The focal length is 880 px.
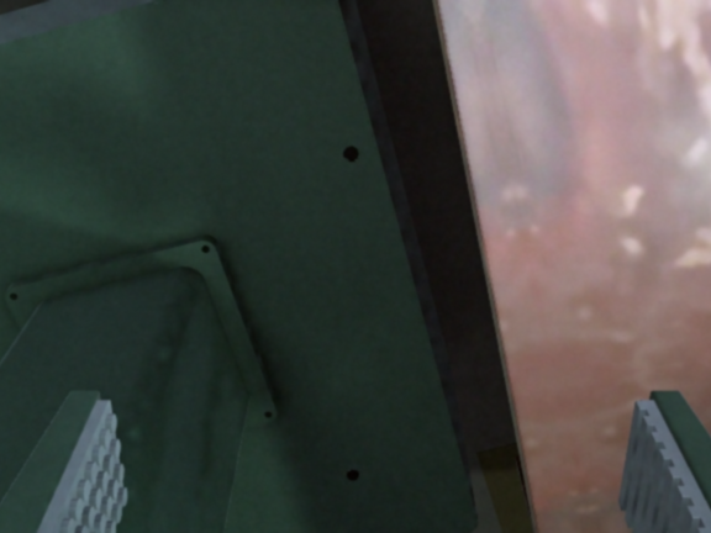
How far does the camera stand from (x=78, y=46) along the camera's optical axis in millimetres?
637

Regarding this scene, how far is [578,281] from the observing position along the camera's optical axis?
0.25 meters

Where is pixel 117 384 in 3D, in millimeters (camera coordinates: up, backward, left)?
(-74, -557, 150)

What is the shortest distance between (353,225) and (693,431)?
56.8cm

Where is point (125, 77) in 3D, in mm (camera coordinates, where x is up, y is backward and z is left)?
(139, -647, 169)

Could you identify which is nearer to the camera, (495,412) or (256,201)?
(256,201)

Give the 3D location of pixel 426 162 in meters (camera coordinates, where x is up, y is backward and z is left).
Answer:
(0.120, -1.015, -0.082)

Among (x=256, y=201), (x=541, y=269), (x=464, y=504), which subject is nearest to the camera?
(x=541, y=269)

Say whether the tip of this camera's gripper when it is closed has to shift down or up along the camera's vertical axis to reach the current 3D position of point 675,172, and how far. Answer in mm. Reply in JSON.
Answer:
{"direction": "up", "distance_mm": 51}

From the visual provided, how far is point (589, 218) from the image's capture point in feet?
0.79

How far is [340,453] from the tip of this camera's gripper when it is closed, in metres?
0.65

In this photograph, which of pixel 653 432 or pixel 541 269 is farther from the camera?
pixel 541 269

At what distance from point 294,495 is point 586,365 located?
0.60 meters

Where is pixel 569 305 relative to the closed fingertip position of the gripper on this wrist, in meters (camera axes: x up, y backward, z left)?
(0.014, -0.091, -0.058)

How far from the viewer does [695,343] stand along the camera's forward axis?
0.26 meters

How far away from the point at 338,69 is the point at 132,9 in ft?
0.50

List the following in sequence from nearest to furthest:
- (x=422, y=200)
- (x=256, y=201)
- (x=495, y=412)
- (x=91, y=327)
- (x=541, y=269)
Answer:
(x=541, y=269)
(x=91, y=327)
(x=256, y=201)
(x=422, y=200)
(x=495, y=412)

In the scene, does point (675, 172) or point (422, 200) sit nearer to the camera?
point (675, 172)

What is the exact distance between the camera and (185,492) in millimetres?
556

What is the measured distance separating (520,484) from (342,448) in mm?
508

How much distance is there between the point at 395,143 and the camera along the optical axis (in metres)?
1.00

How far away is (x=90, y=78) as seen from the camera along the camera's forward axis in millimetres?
647

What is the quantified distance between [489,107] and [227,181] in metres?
0.47

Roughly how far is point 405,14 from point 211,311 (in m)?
0.42

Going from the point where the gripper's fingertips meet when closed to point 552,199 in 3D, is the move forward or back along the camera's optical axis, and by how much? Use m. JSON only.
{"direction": "forward", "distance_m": 0.076}

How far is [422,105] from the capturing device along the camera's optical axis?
0.99m

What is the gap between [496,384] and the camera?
45.28 inches
